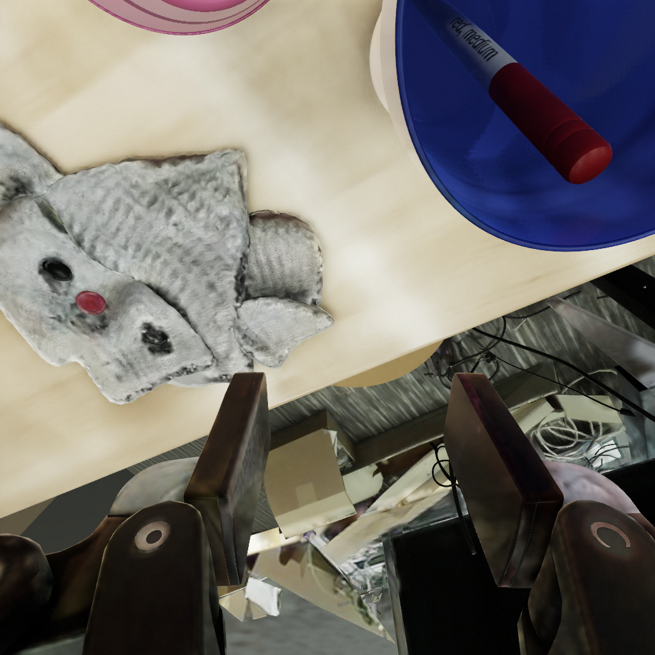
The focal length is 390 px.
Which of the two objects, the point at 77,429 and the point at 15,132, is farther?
the point at 77,429

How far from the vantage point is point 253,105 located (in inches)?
8.06

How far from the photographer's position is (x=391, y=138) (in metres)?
0.214

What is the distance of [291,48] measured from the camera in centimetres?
19.2

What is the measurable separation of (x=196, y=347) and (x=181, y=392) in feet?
0.175

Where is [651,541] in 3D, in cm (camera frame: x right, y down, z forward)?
(4.1, 2.7, 4.9)

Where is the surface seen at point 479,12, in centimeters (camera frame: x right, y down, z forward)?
(7.1, -14.7, 18.4)

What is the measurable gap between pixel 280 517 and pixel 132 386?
137.7cm

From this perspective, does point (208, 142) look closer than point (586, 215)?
No

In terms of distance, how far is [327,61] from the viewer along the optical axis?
0.195m

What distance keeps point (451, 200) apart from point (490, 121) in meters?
0.122

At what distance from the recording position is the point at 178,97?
0.202 meters

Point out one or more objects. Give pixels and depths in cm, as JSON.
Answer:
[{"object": "grey knitted animal", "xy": [132, 309], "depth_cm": 25.7}, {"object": "open carton", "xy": [293, 451], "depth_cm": 148.6}, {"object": "red marker pen", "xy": [441, 14], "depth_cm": 15.5}]

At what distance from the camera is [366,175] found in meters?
0.224

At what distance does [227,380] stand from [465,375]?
0.232m

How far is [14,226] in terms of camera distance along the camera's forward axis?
0.230 m

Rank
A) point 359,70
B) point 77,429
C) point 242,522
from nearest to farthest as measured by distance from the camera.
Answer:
1. point 242,522
2. point 359,70
3. point 77,429

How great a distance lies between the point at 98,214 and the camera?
0.746ft
